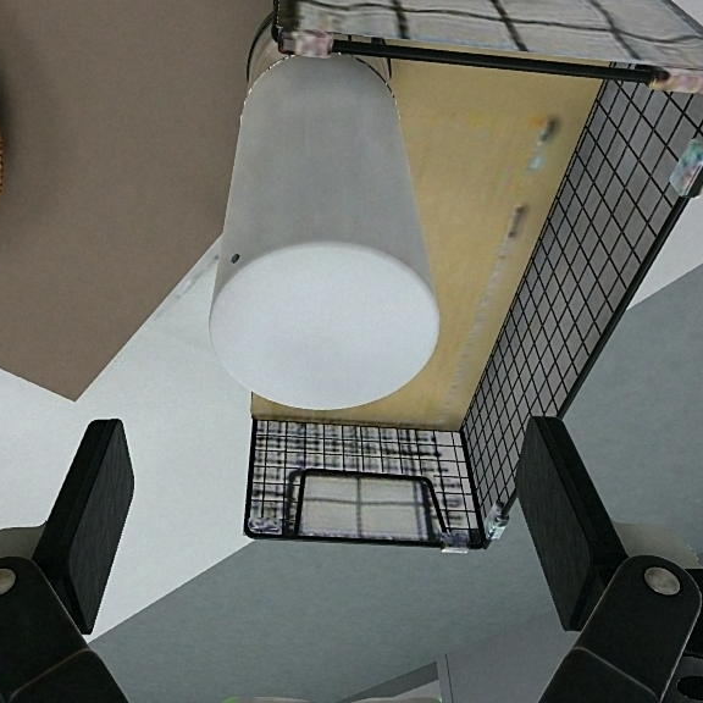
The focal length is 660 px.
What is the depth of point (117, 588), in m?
1.01
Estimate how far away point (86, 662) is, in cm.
8.5
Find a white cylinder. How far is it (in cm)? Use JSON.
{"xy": [316, 193], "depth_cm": 16.9}
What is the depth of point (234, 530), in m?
0.89
